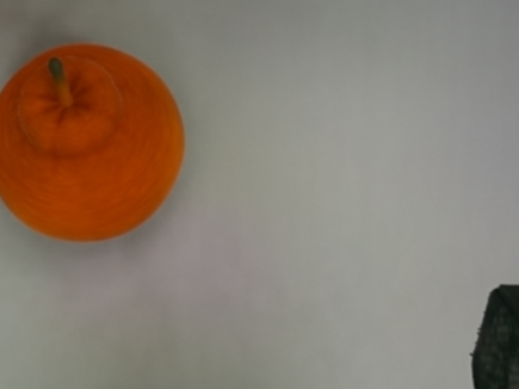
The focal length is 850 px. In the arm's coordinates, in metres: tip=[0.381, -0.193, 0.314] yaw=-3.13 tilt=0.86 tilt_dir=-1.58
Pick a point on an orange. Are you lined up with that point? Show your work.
Orange: pixel (117, 130)
Going straight down, the gripper lands at: (186, 367)
Offset right in the image ≈ -0.028 m
Offset up in the image ≈ 0.090 m
Image right, in the arm's axes = (cos(yaw), sin(yaw)) = (cos(-3.13), sin(-3.13)) = (-1.000, -0.012)
Image up, in the arm's axes = (-sin(yaw), cos(yaw)) = (0.012, -1.000)
Move = offset right * image right + offset up * image up = -0.028 * (-1.000, -0.012) + 0.090 * (0.012, -1.000) = (0.029, -0.090) m
Target = tip + move = (0.381, -0.193) + (0.029, -0.090) = (0.410, -0.283) m
Length of the move = sqrt(0.029^2 + (-0.090)^2) = 0.095 m
Lined up (within 0.02 m)? 0.095 >= 0.02, so no
